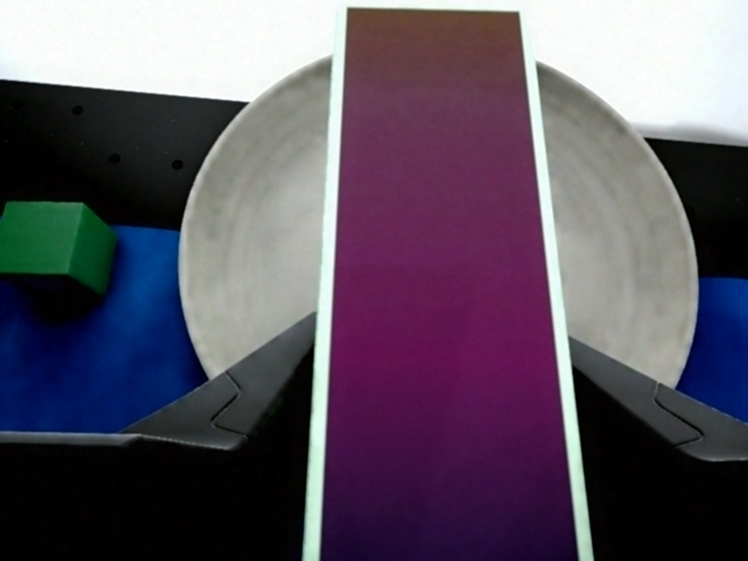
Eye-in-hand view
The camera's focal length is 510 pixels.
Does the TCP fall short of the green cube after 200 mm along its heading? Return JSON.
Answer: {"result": false}
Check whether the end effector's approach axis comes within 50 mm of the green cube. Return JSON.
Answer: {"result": false}
